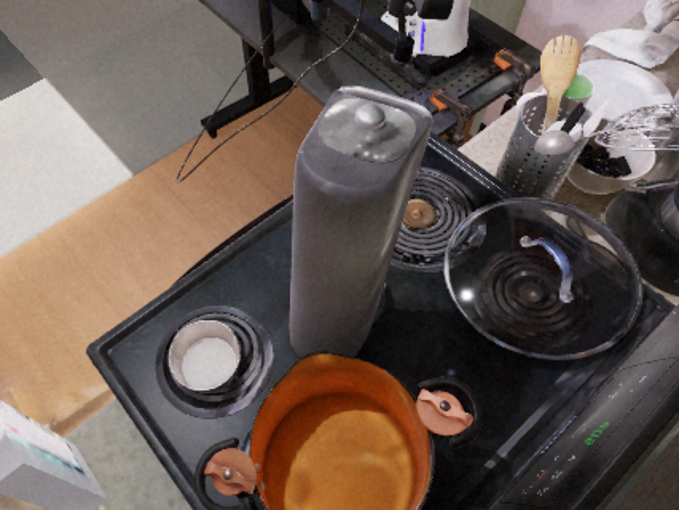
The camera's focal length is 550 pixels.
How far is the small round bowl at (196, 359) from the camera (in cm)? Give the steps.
Physical span ≈ 10.7 cm
Opposite edges: (169, 357), (239, 357)
Apparent span = 239 - 169 = 70 px
Distance = focal length · physical span / apparent span = 550 · 10.7 / 70 = 84.1 cm
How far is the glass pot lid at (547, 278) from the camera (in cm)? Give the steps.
Physical span ≈ 30.6 cm
Opposite edges: (444, 278), (641, 278)
Apparent span = 641 - 444 = 197 px
Distance = focal length · physical span / apparent span = 550 · 30.6 / 197 = 85.4 cm
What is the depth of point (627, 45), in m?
1.254
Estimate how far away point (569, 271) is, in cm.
81.6
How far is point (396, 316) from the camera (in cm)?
90.2
